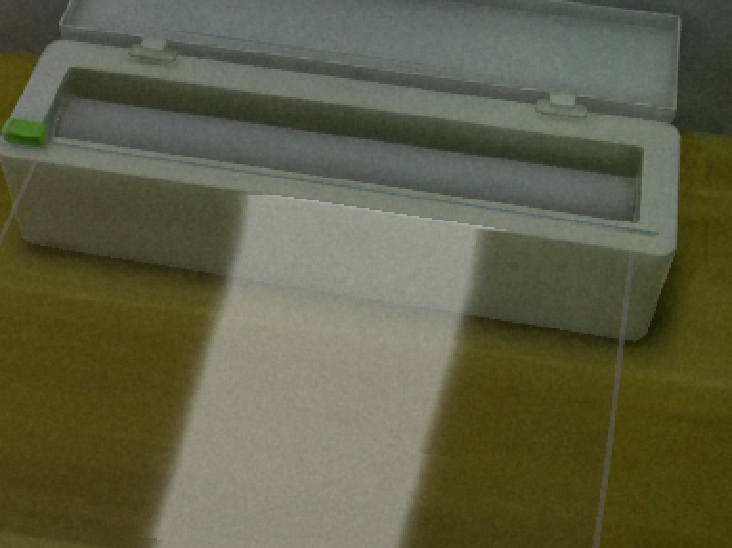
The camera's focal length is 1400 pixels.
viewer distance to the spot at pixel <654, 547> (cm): 66.8
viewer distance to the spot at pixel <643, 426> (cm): 71.0
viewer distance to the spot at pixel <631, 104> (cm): 73.8
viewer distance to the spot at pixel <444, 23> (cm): 78.6
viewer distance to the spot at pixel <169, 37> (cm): 77.8
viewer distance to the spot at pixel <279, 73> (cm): 75.4
